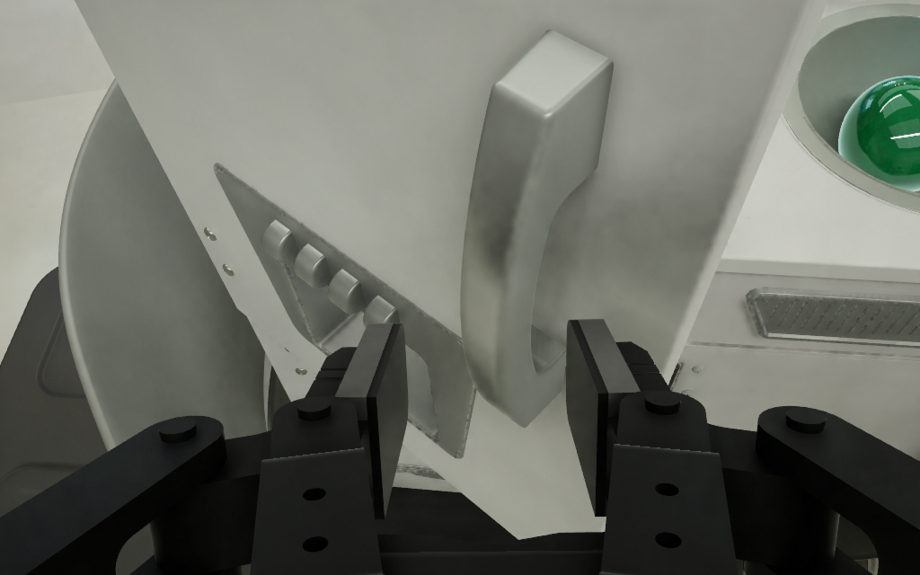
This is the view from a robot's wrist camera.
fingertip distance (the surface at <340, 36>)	87mm
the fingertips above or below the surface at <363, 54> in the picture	below
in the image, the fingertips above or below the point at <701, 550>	above
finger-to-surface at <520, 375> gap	39mm
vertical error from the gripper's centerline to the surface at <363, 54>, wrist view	60mm up
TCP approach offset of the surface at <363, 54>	45mm
